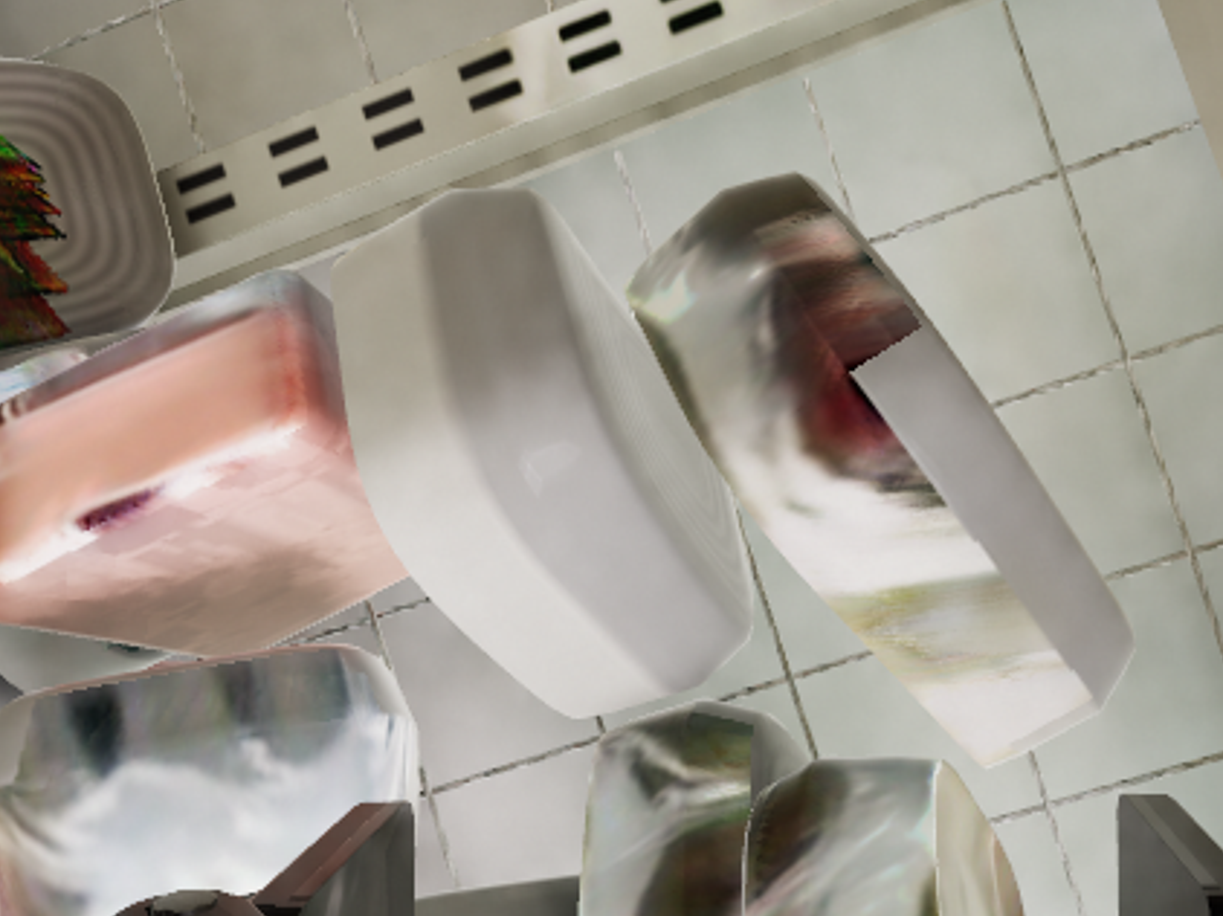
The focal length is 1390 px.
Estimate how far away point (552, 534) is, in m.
0.261
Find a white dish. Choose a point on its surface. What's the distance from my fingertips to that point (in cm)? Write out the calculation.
Where the fingertips would meet: at (768, 859), depth ≈ 16.7 cm
White dish: at (497, 430), depth ≈ 24.9 cm
Forward = object depth − fingertip depth = 24.9 − 16.7 = 8.2 cm
Right of the fingertips ≈ -5.1 cm
Down from the fingertips ≈ -4.6 cm
Total distance = √(forward² + right² + down²) = √(8.2² + (-5.1)² + (-4.6)²) = 10.7 cm
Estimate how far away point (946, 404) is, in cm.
24.9
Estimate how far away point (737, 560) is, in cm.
34.8
